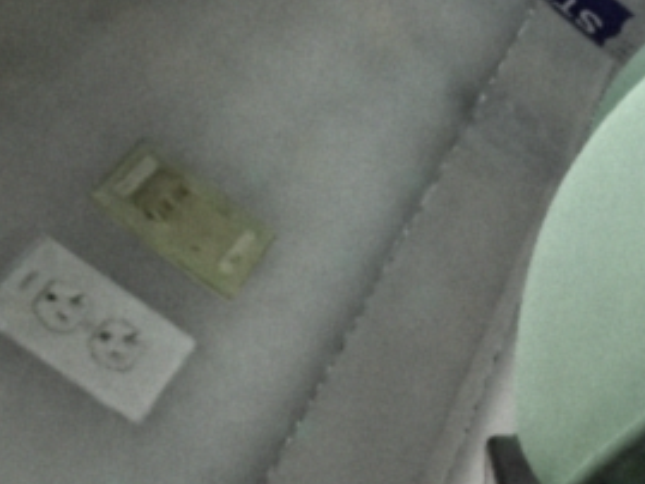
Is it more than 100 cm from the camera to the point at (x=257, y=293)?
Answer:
No.
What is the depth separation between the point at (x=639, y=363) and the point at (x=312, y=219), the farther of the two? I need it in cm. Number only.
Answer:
56.9
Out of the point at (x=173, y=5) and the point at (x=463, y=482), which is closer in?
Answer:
point at (x=463, y=482)
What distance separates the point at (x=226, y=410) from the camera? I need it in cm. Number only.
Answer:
58.1
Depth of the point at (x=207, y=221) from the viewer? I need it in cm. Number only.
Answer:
63.9
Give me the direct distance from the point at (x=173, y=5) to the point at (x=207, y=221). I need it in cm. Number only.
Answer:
19.6
